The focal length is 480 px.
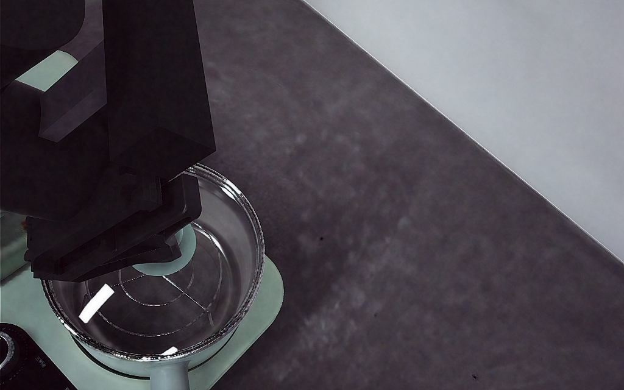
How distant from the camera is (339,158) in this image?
0.619m

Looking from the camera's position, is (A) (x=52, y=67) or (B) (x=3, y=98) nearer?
(B) (x=3, y=98)

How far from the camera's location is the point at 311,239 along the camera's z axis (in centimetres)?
55.5

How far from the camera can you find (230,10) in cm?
69.1

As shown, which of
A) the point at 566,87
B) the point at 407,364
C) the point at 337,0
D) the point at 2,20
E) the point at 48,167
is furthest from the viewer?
the point at 337,0

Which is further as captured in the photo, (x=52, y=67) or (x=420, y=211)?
(x=420, y=211)

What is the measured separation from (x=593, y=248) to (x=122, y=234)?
2.090 ft

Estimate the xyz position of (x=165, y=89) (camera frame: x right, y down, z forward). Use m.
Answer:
(-0.049, -0.035, 0.162)

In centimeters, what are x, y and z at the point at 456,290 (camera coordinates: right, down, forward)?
(17.0, 11.4, 57.3)

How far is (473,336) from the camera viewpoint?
55.1 centimetres

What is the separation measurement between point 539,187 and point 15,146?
661 mm

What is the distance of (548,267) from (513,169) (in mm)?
149

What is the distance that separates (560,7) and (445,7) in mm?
137

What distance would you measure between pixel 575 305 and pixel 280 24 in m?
0.548

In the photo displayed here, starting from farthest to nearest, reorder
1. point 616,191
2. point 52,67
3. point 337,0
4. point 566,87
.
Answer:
point 337,0
point 616,191
point 566,87
point 52,67

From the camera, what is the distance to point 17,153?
7.56 inches

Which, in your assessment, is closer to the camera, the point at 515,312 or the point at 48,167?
the point at 48,167

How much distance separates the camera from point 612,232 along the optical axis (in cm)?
65.5

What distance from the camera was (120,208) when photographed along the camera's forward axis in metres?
0.211

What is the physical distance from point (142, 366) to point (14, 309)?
136mm

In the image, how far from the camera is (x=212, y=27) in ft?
2.189

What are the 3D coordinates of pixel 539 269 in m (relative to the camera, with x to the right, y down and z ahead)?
(0.291, 0.095, 0.620)

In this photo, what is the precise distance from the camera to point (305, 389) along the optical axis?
18.79 inches
